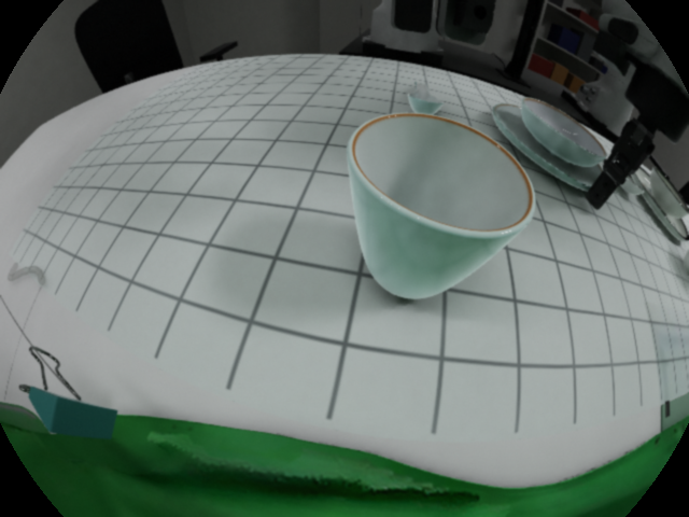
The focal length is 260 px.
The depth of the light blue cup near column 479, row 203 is 111 millimeters.
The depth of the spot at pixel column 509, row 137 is 218 millimeters.
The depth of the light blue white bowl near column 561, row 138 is 182 millimeters.
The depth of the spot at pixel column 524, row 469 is 80 millimeters.
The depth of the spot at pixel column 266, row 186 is 178 millimeters.
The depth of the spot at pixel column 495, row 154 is 95 millimeters.
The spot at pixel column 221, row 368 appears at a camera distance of 110 millimeters.
